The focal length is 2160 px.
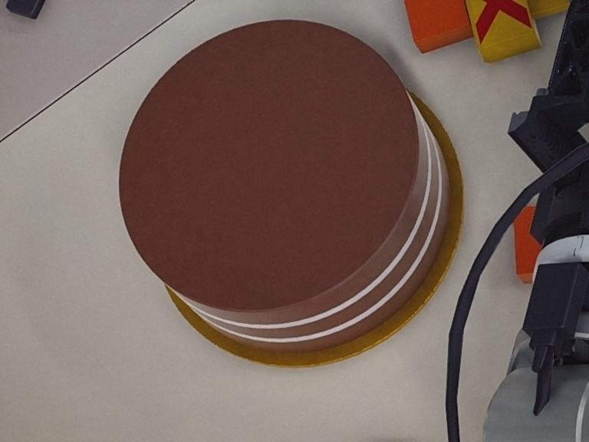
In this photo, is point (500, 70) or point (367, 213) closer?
point (367, 213)

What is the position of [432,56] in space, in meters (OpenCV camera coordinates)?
(0.066, -0.079, 1.033)

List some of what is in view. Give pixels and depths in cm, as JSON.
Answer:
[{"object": "cake", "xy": [297, 186], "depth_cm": 95.3}]

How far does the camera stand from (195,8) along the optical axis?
1.079 m

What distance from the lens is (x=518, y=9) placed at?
100.7 cm

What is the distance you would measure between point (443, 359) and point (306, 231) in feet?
0.302

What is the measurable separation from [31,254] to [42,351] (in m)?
0.051

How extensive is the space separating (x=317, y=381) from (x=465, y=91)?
15.5cm

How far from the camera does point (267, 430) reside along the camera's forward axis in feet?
3.253

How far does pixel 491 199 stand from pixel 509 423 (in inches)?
10.92

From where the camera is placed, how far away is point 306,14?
106.0cm

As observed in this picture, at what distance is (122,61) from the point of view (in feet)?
3.546

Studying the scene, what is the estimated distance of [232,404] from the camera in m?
1.001

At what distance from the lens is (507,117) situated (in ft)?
3.316

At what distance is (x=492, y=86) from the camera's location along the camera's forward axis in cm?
101.8

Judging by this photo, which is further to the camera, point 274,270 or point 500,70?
point 500,70

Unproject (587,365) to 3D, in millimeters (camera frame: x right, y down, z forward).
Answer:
(100, 49, 740)
